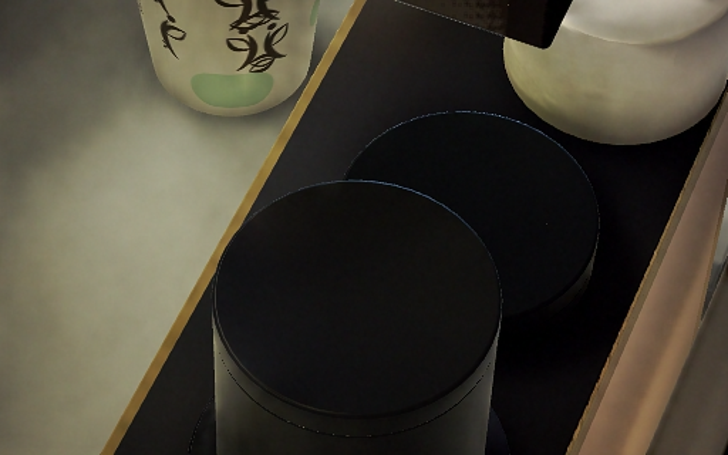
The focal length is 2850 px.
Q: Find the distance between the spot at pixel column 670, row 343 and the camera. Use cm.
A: 89.9
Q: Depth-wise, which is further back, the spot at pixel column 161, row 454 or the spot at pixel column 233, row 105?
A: spot at pixel column 233, row 105
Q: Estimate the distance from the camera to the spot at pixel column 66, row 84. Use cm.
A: 106.3
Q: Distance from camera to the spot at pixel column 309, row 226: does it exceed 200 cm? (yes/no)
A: No
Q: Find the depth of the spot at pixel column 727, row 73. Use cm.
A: 81.4
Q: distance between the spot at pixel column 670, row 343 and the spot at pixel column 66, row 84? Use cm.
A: 28.0
